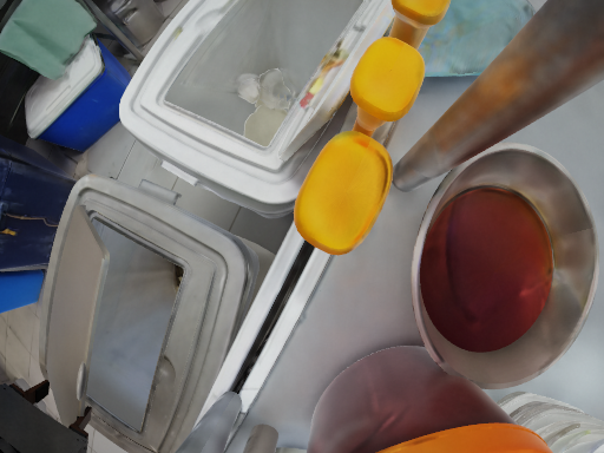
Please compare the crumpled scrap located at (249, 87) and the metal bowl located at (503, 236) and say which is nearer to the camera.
The closer one is the metal bowl.
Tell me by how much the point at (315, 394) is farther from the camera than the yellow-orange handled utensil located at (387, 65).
12.2 cm farther.
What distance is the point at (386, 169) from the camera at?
Somewhere near 9.5 cm.
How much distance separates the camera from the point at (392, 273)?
21.8 cm from the camera.
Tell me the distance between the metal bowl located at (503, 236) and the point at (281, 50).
Around 67.5 cm.
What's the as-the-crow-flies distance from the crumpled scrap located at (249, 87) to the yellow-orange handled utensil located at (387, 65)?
My estimate is 67.8 cm.
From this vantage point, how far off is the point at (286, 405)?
Depth: 21.7 cm.
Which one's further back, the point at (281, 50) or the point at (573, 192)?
Looks like the point at (281, 50).
